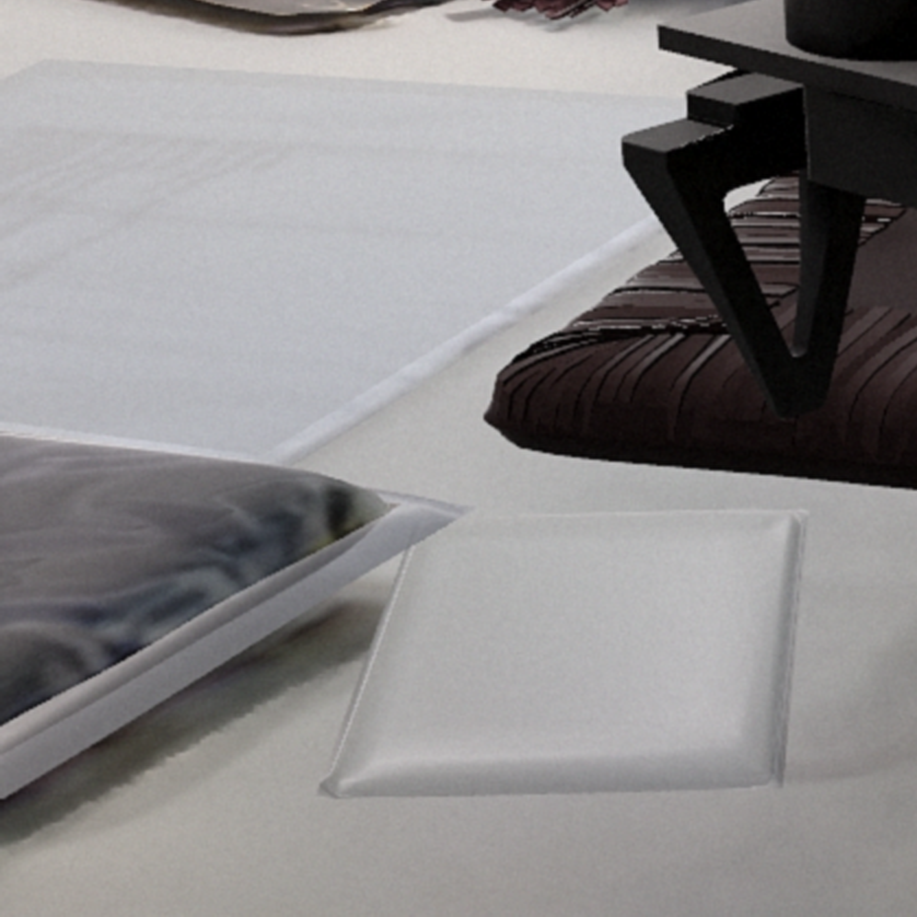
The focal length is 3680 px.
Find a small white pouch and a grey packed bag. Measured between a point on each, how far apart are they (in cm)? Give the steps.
Small white pouch: pixel (637, 701), depth ≈ 81.1 cm
Grey packed bag: pixel (128, 629), depth ≈ 83.0 cm
Gap across the image ≈ 11.6 cm
Depth gap = 83.0 - 81.1 = 1.9 cm
Distance = sqrt(gap across the image^2 + depth gap^2) = sqrt(11.6^2 + 1.9^2) = 11.8 cm
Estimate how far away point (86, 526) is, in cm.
86.6
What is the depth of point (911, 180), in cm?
78.8
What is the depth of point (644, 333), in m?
0.969
